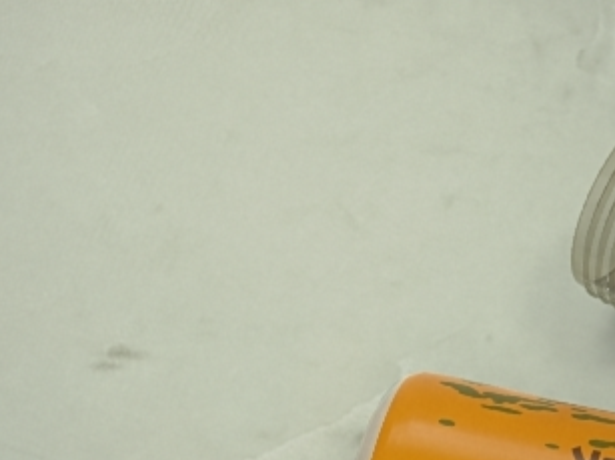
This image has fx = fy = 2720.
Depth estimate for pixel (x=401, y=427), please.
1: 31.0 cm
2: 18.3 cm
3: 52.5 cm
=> 3
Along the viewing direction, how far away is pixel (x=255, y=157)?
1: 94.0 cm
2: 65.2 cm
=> 2
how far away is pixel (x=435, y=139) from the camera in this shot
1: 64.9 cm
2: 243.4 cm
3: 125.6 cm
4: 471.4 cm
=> 1
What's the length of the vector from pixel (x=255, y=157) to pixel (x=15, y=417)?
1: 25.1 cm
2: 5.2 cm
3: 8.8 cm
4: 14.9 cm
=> 3
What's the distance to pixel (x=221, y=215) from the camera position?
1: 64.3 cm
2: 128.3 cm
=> 1
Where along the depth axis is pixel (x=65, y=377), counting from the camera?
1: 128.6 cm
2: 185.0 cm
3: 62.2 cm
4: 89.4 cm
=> 3
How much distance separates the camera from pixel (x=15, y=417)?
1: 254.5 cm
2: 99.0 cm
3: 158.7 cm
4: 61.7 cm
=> 4
